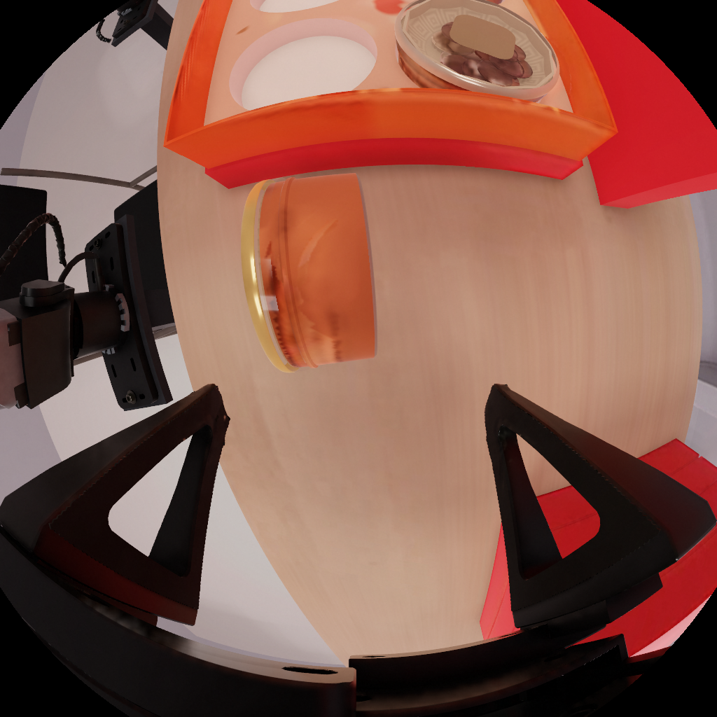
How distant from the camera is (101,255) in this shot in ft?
0.711

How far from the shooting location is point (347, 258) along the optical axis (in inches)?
4.37

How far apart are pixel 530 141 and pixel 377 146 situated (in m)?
0.106

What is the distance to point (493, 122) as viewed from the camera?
0.122 metres

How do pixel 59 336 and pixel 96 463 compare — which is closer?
pixel 96 463

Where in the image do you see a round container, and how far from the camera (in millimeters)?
[271, 326], 119 millimeters

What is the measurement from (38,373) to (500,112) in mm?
341

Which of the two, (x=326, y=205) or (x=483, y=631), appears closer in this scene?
(x=326, y=205)

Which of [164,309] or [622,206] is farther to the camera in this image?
[164,309]

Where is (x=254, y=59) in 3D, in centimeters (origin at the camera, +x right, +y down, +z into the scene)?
(-8.8, -25.3, 14.3)

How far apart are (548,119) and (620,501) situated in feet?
0.626

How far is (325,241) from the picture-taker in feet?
0.359

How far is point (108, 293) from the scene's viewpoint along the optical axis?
0.697 feet

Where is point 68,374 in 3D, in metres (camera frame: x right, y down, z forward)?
(-0.236, 0.013, 0.154)

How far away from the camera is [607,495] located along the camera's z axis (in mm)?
36

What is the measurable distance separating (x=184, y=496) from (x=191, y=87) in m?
0.247

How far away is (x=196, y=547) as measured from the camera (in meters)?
0.064

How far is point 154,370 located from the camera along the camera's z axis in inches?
9.86
